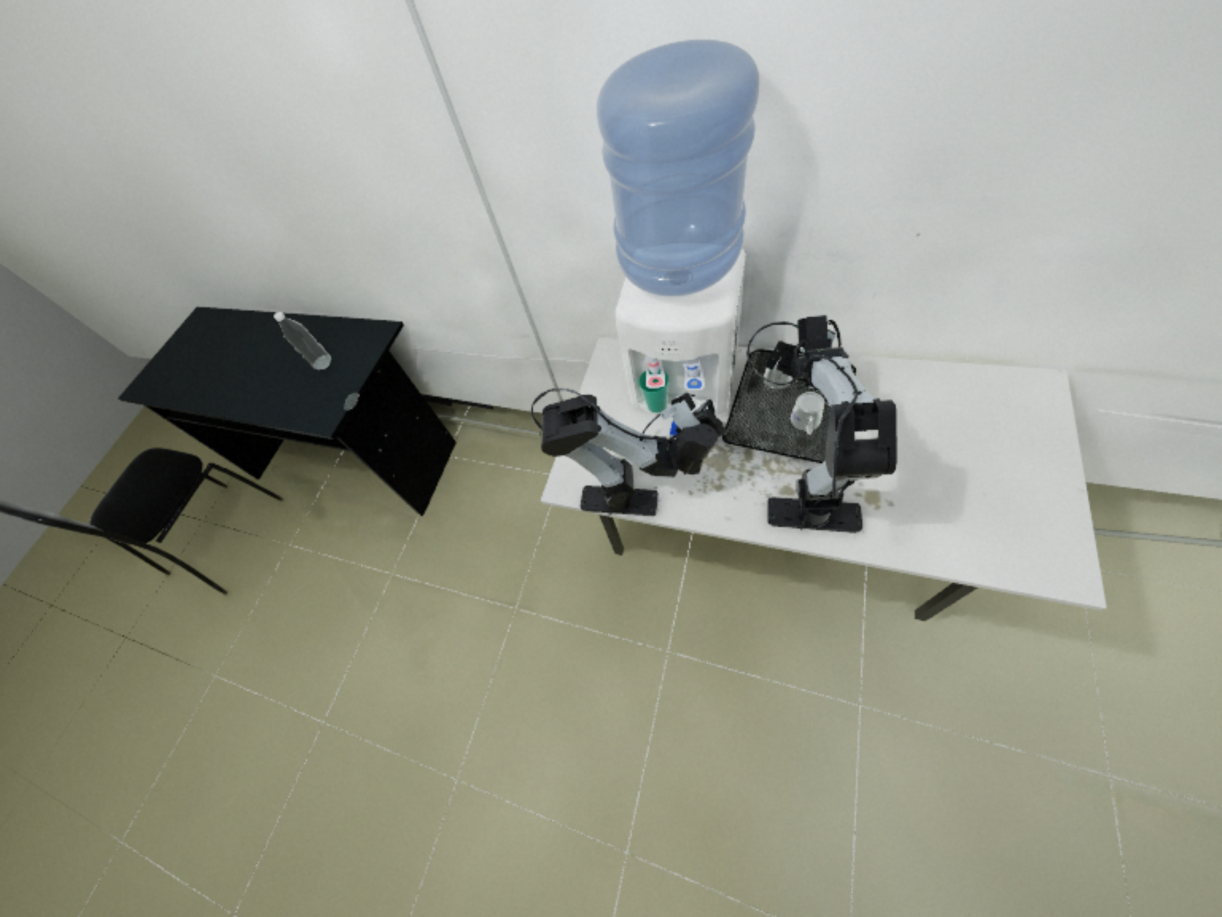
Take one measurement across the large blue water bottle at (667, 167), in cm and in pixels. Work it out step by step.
Physical size ≈ 24.7 cm
Edge pixels: (606, 167), (746, 167)
Size in pixels = 746 − 606 = 140 px
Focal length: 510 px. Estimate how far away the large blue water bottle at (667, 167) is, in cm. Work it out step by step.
Depth = focal length × physical size ÷ size in pixels = 510 × 24.7 ÷ 140 = 90.0 cm
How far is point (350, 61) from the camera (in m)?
1.135
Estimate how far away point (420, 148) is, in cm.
127.2
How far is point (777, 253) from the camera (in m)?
1.225
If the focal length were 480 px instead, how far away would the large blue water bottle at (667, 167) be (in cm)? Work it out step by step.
Depth = focal length × physical size ÷ size in pixels = 480 × 24.7 ÷ 140 = 84.7 cm
